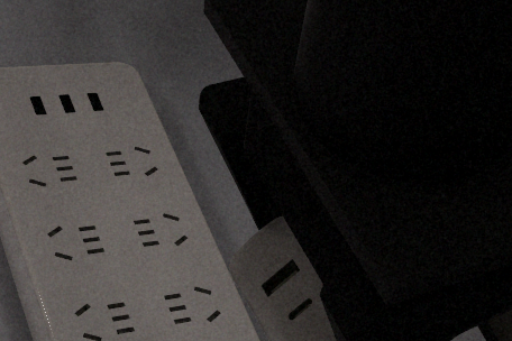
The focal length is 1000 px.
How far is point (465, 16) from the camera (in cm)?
19.5
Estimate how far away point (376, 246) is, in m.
0.22
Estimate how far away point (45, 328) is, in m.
0.40
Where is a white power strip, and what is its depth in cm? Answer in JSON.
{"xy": [163, 323], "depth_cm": 41.7}
